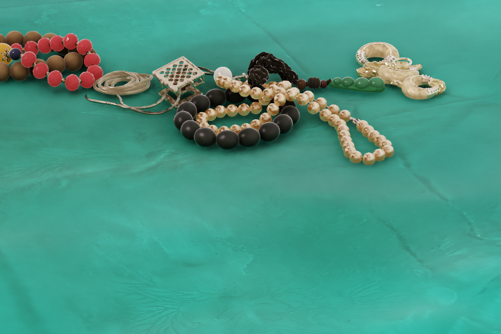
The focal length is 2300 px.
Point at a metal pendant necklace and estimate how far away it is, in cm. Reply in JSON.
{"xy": [195, 78], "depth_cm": 138.7}
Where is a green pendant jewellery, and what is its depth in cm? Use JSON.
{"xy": [266, 65], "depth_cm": 139.8}
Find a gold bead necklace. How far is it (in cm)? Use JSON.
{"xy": [280, 92], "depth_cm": 135.8}
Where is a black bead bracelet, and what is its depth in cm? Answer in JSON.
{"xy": [292, 118], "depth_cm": 134.6}
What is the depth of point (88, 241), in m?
1.21
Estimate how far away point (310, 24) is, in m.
1.50
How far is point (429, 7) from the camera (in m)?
1.52
